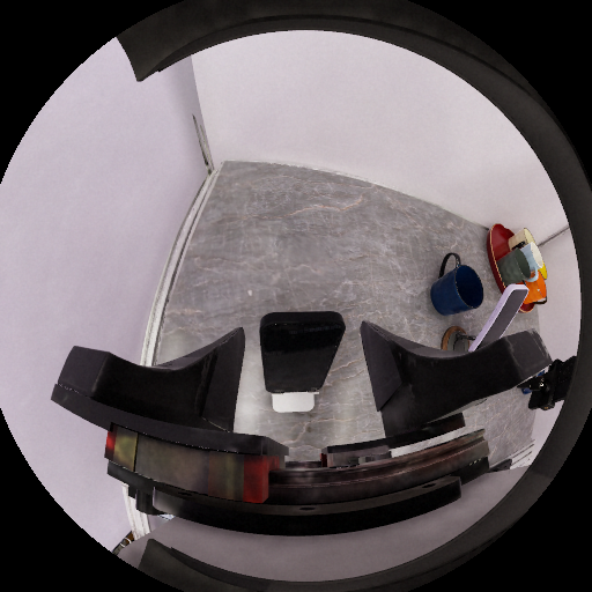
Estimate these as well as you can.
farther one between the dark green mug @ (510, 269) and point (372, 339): The dark green mug @ (510, 269).
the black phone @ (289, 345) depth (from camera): 19.7cm.
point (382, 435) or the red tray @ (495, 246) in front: Point (382, 435).
